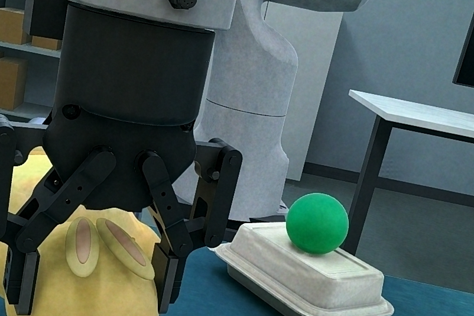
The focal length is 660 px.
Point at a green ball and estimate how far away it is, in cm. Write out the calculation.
Location: (307, 232)
Edge pixels: (286, 223), (348, 223)
Apparent size = 348 − 286 = 62 px
Actual size ≈ 6.1 cm
Distance from the camera = focal length × actual size / apparent size = 660 × 6.1 / 62 = 64.9 cm
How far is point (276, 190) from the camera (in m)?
0.90
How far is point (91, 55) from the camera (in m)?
0.31
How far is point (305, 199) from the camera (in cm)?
65.9
